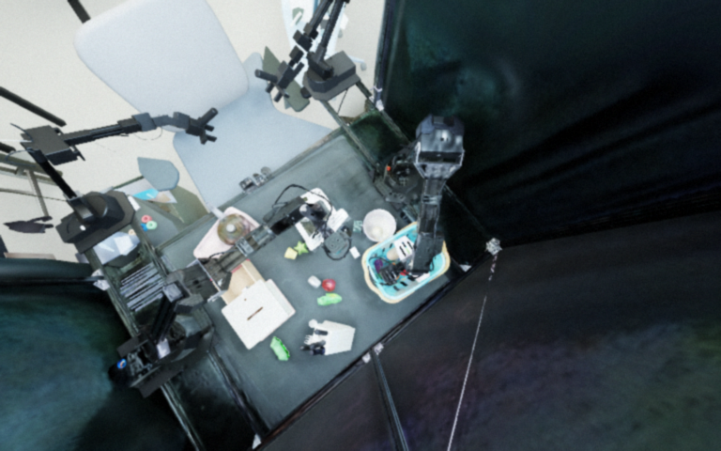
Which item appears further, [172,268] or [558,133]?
[172,268]

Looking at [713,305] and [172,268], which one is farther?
[172,268]

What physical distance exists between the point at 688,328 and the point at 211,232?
3.634 feet

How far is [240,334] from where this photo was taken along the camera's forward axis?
0.753 metres

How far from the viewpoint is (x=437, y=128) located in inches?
20.44

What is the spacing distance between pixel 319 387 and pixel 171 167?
3.736 feet

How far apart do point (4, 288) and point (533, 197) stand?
4.567 ft

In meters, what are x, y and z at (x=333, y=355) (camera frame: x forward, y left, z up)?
(0.851, 0.092, -0.448)

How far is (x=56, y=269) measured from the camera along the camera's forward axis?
0.791 meters

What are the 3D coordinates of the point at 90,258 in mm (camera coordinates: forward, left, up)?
(870, 952, -118)

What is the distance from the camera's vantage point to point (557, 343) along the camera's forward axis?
356mm

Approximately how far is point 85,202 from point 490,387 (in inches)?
48.37

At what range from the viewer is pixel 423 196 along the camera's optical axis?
56.9cm

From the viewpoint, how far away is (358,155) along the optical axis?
100.5cm

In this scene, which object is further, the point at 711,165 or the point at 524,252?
the point at 524,252

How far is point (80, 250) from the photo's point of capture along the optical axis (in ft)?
2.829

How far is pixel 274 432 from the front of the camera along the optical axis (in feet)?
2.582

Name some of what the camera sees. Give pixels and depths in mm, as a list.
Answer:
- box [249, 324]: 759 mm
